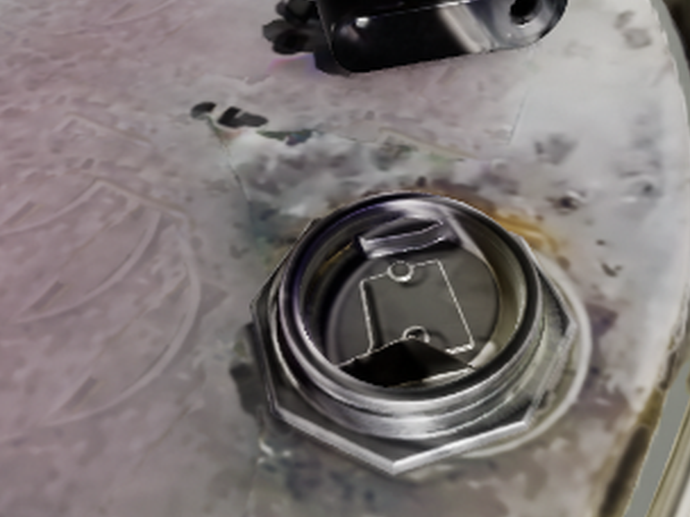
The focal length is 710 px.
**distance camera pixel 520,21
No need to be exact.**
9 inches.

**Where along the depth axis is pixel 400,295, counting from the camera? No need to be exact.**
7 inches.

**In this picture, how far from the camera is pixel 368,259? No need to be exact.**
7 inches.

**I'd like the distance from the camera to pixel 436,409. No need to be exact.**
6 inches.

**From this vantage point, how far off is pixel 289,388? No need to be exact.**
7 inches.

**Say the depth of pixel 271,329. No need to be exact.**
7 inches.

